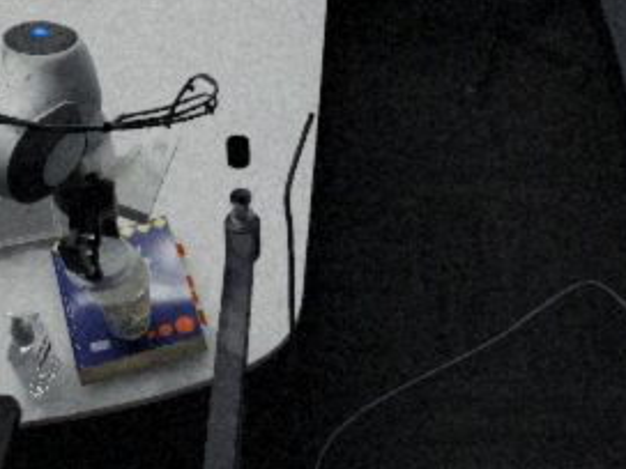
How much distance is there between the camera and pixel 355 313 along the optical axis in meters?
2.199

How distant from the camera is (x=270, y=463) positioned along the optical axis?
1926 mm

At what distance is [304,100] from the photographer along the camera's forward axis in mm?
1629

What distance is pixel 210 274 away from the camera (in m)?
1.353

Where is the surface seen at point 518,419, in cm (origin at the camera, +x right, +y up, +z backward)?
(50.4, -45.3, -200.5)

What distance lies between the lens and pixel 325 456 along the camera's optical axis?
193.8cm

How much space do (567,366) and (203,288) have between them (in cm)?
115.5

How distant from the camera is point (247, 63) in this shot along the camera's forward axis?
1.696 m

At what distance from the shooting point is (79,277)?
1.092m

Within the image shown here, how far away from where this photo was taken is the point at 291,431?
1.979 metres

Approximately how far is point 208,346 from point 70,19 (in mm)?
861

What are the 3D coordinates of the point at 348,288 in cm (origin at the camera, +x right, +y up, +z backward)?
(9.9, -14.7, -225.1)

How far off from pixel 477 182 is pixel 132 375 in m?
1.536

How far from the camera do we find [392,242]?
235.8 centimetres

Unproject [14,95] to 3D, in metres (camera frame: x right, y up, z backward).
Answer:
(-0.278, 0.130, -0.808)
